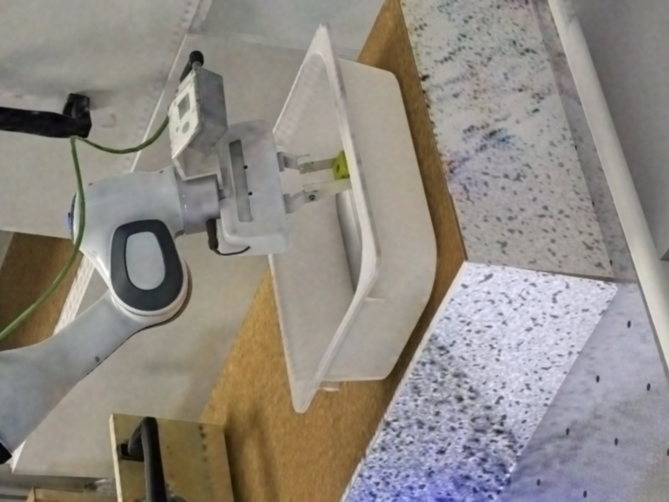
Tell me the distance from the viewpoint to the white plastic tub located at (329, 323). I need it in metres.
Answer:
3.60
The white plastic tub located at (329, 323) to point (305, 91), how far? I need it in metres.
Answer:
0.30
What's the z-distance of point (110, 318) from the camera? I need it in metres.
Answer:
3.57
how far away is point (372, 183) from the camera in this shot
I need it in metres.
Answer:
3.42
